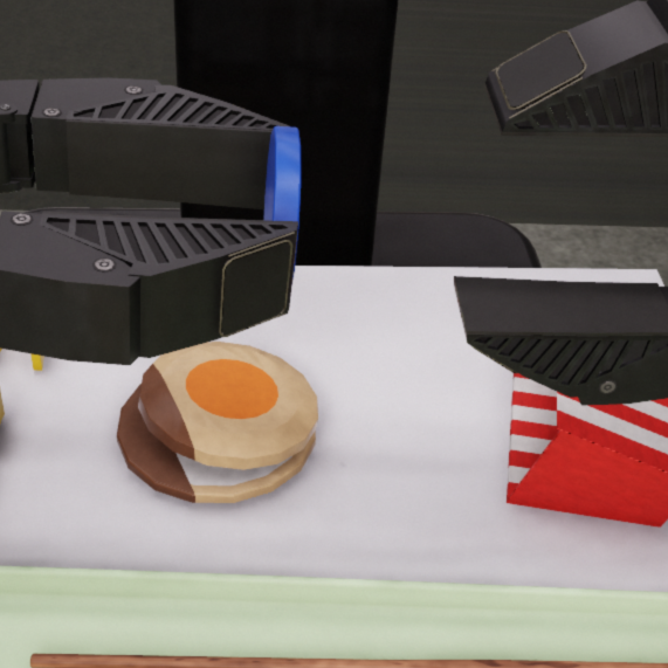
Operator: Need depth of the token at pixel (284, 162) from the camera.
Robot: Around 289 mm.
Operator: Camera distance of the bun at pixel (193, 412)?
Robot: It's about 456 mm away.
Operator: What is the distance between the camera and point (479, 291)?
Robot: It's about 332 mm away.
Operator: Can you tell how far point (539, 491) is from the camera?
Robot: That's 459 mm.
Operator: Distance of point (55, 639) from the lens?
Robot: The camera is 398 mm from point (55, 639).
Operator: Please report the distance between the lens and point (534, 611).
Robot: Looks like 420 mm.
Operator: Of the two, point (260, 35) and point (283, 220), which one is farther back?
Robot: Point (260, 35).
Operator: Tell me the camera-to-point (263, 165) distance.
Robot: Looks like 326 mm.
